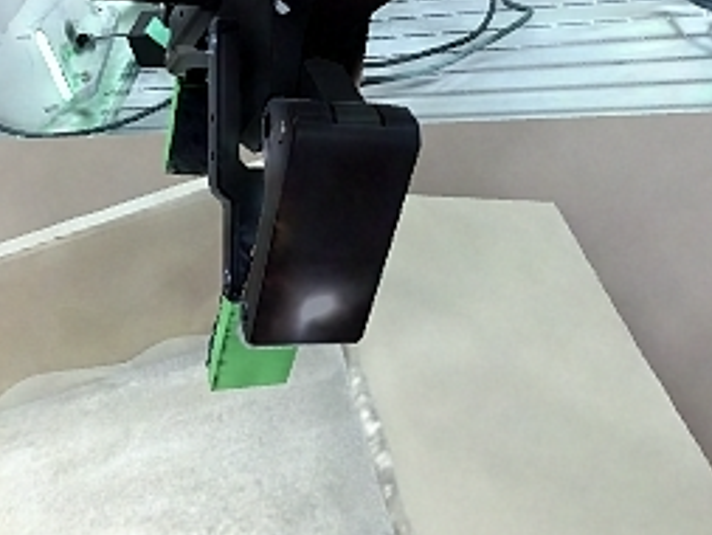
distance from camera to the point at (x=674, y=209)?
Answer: Around 50.1 cm
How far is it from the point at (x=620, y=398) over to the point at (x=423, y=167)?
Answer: Around 22.5 cm
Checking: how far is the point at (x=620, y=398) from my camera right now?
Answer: Around 37.9 cm
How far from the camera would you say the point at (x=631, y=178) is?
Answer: Around 52.2 cm
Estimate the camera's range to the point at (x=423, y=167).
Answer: Around 56.2 cm
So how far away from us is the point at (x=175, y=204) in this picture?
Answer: Around 42.0 cm
